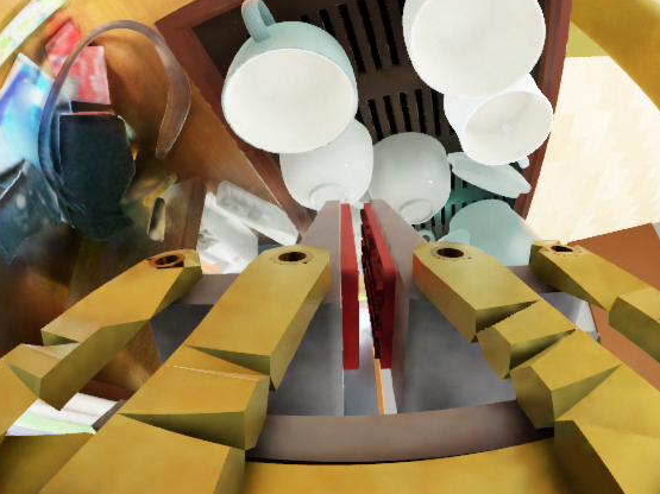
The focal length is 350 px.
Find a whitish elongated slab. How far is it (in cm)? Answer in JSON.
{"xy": [274, 219], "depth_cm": 34.5}
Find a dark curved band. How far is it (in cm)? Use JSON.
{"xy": [173, 120], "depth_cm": 21.0}
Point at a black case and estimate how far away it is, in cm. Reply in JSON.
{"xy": [108, 157], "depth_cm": 21.7}
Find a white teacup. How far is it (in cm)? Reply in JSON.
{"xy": [464, 46], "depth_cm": 15.4}
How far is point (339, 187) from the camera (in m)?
0.20
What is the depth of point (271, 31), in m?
0.13
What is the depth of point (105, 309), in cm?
3.6
